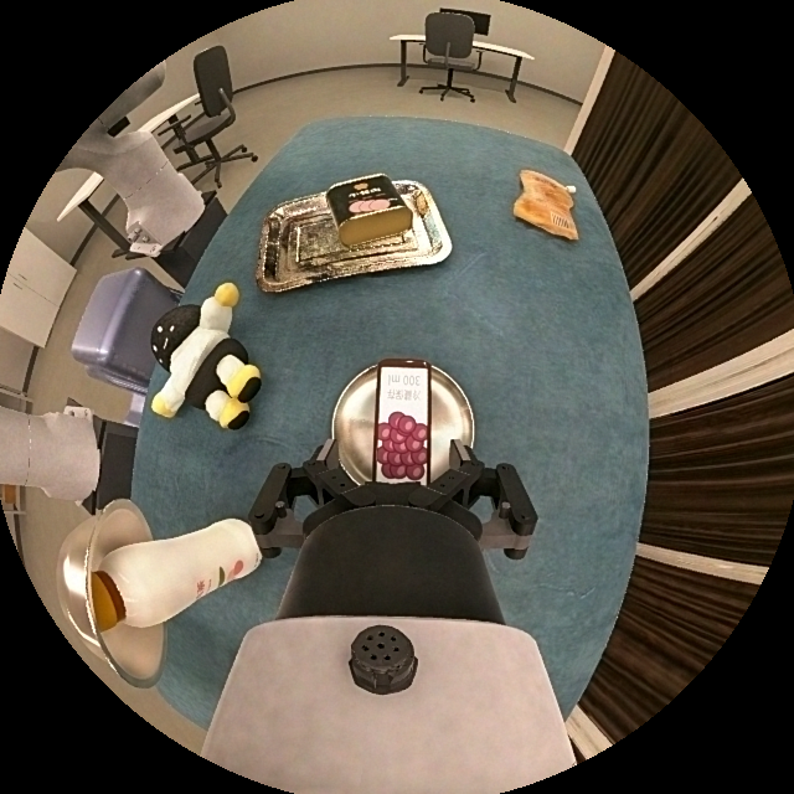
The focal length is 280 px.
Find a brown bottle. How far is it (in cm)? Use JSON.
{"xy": [405, 395], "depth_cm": 23.9}
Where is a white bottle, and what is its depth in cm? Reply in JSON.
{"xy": [176, 583], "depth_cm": 12.0}
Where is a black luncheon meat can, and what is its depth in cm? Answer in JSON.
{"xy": [377, 220], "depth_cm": 30.6}
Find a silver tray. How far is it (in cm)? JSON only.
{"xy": [294, 261], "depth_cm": 33.6}
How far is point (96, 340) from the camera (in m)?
0.294
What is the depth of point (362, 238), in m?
0.330
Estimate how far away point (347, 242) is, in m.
0.328
